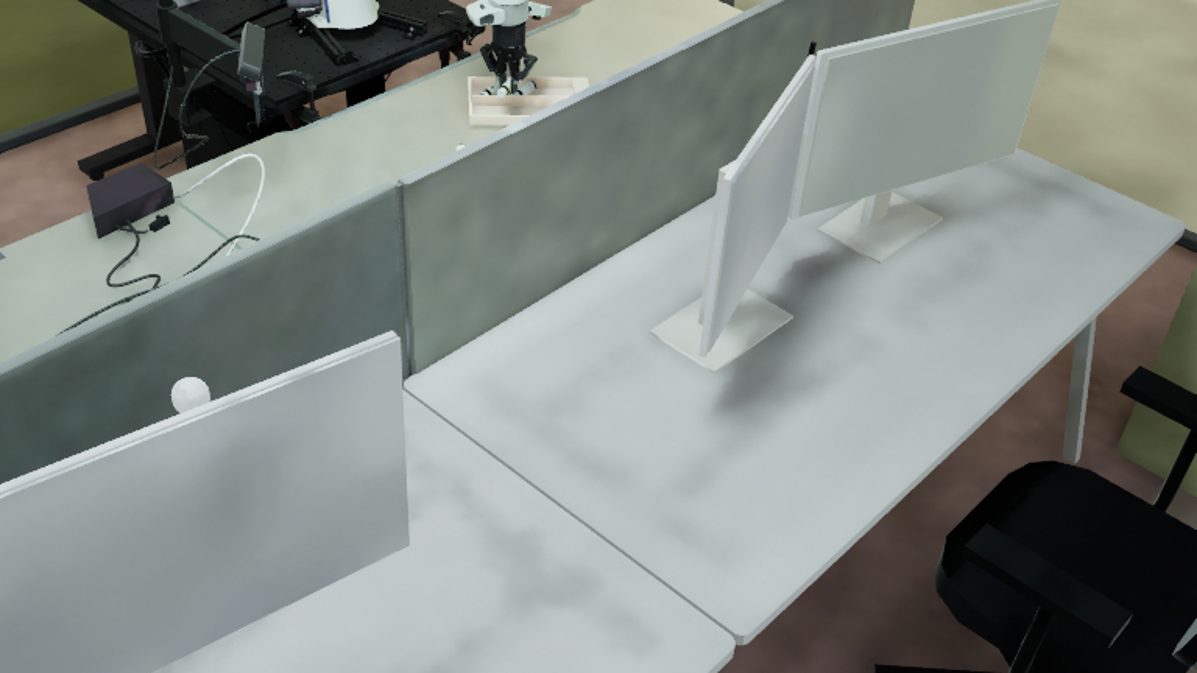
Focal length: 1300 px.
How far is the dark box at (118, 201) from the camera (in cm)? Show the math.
Physical size ≈ 17.0 cm
Edge pixels: (92, 212), (169, 181)
Size in the image = √((169 - 92)² + (212 - 181)²) = 83 px
Depth = focal length · physical size / size in the image = 1300 · 17.0 / 83 = 266.3 cm
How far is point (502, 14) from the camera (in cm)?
278.9
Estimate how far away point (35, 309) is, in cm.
239.0
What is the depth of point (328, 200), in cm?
271.4
